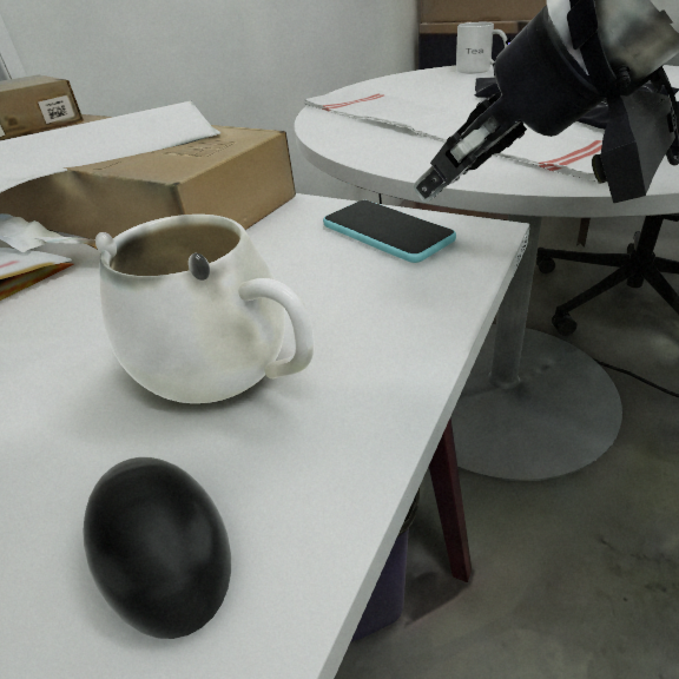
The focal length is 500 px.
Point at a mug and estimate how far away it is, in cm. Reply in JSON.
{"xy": [175, 323], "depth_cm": 28.2}
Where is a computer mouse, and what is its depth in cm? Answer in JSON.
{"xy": [157, 538], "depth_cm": 21.9}
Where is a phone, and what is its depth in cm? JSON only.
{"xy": [388, 233], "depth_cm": 51.0}
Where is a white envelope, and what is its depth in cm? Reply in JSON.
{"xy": [76, 146], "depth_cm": 53.3}
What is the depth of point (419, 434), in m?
0.308
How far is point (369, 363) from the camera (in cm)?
36.4
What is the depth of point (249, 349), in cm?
30.7
